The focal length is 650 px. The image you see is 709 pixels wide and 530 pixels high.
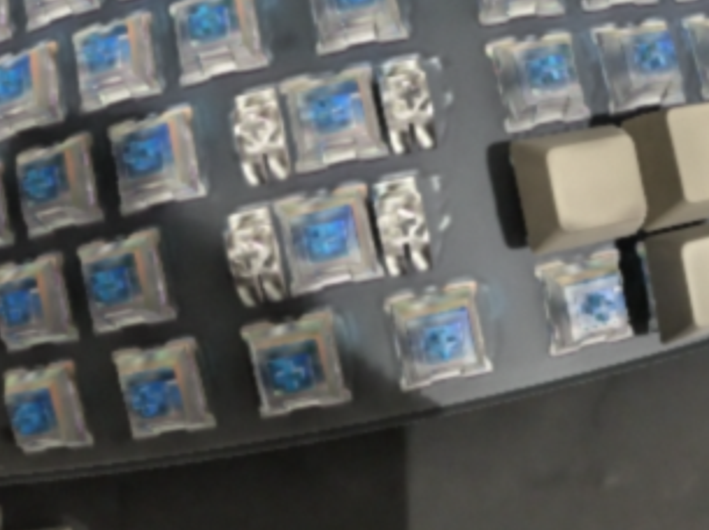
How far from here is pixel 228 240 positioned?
103 mm

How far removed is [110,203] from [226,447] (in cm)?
4.7

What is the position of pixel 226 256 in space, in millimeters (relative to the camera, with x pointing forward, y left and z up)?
(108, 22, 1)

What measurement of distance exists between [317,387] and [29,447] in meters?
0.056

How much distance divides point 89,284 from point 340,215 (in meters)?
0.043

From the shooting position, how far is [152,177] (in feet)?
0.332

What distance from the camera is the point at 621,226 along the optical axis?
91 millimetres

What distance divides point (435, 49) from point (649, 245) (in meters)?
0.048

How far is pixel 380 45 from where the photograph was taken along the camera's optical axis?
0.347 feet

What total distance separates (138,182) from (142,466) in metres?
0.051

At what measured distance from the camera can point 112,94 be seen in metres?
0.105

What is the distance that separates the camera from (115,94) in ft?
0.346

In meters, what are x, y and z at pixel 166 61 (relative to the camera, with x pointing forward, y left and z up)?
(0.107, 0.033, 0.035)

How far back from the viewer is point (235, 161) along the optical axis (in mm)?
107

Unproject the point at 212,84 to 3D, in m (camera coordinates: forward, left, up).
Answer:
(0.107, 0.025, 0.031)

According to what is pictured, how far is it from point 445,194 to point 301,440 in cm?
4.9

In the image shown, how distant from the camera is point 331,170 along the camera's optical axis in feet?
0.350

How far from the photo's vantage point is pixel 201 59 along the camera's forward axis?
0.102 meters
